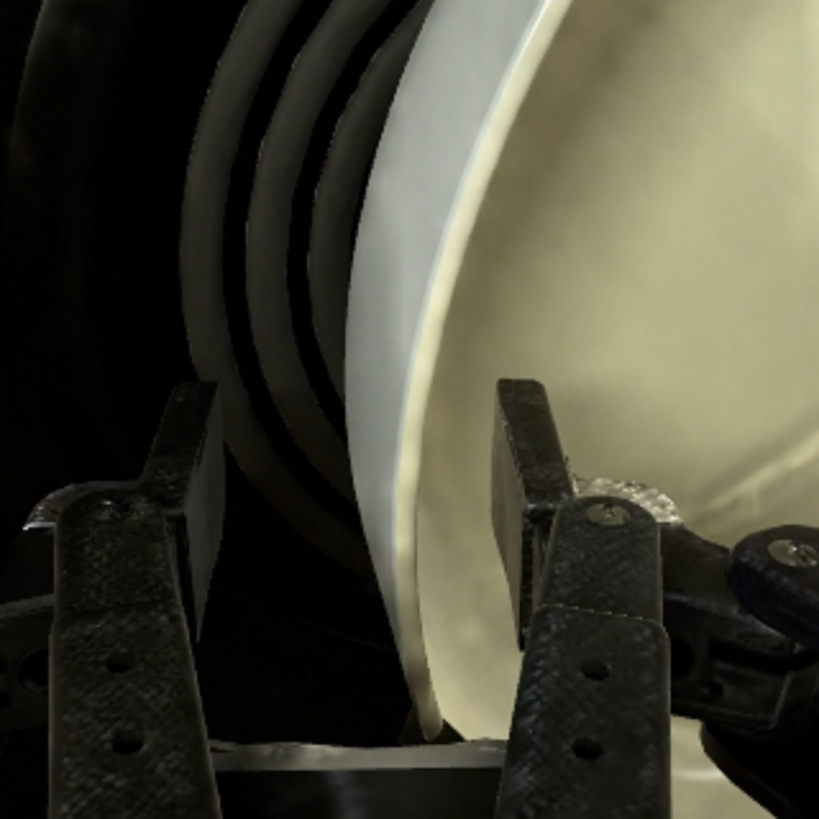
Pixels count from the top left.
<question>Relative to where the hand is now, is pixel (277, 572) left or right? Return JSON.</question>
<answer>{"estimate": "left"}</answer>
<question>How far forward of the tool tip is pixel (277, 572), along the tool axis in inches? Return JSON.</question>
<answer>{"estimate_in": 1.8}</answer>
<question>I'm the arm. In my wrist camera, how far is pixel (277, 572) above or below where I'm pointing in inches? Return JSON. Positive means down.</question>
<answer>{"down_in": 2.3}</answer>
